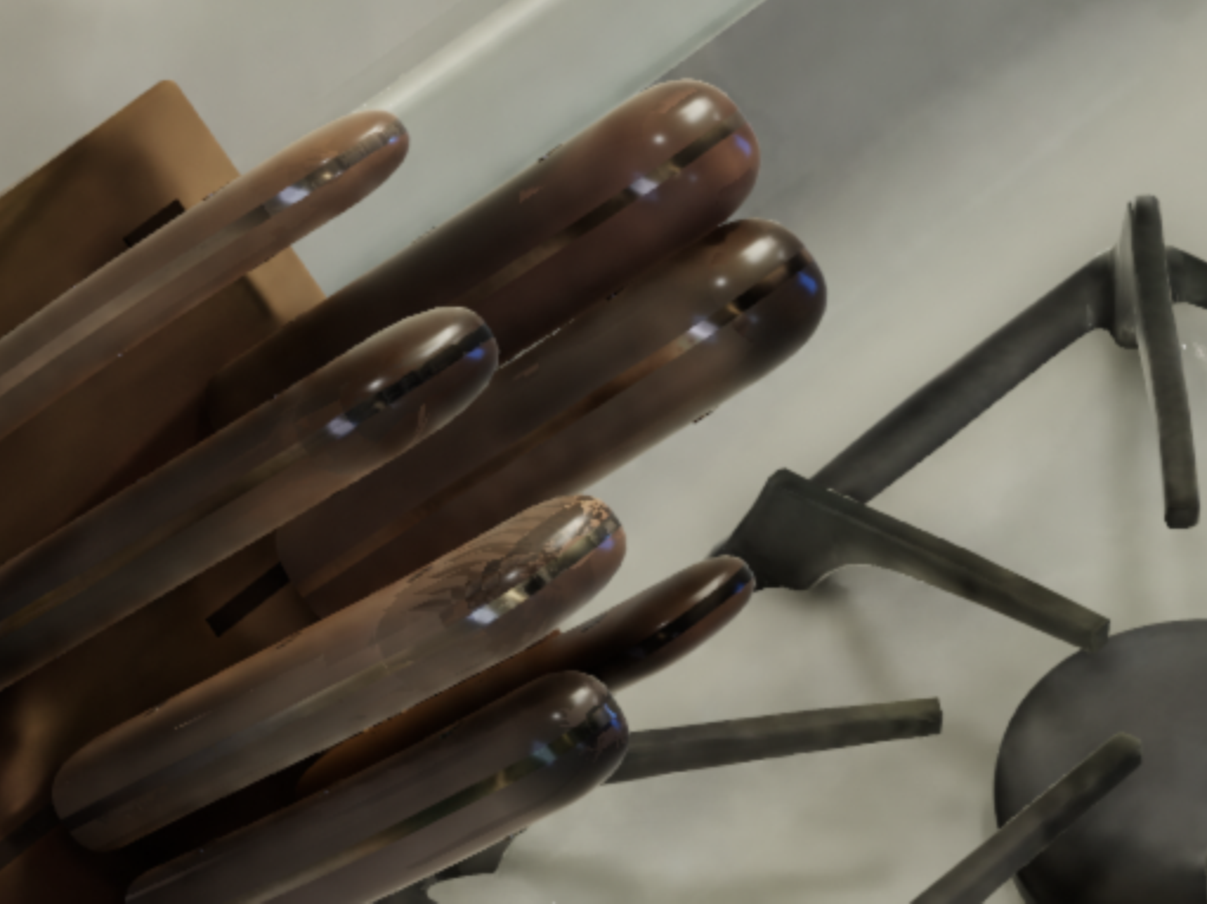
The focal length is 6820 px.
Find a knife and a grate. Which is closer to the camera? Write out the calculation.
Knife: at (511, 751), depth ≈ 92.7 cm
Grate: at (801, 536), depth ≈ 133.4 cm
Comparison: 92.7 < 133.4
Answer: knife
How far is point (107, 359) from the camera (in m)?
0.954
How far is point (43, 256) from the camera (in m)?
1.035
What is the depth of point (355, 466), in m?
0.909
